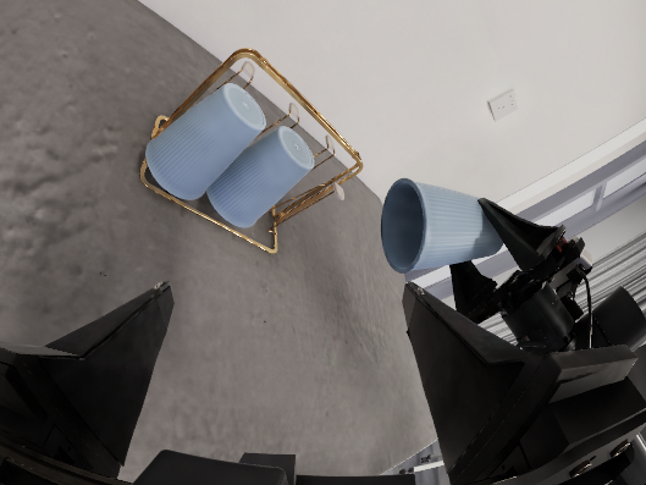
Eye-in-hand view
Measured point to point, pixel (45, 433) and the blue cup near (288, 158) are 31 cm apart.
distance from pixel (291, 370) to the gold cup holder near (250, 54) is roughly 38 cm
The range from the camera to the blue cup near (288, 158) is 33 cm.
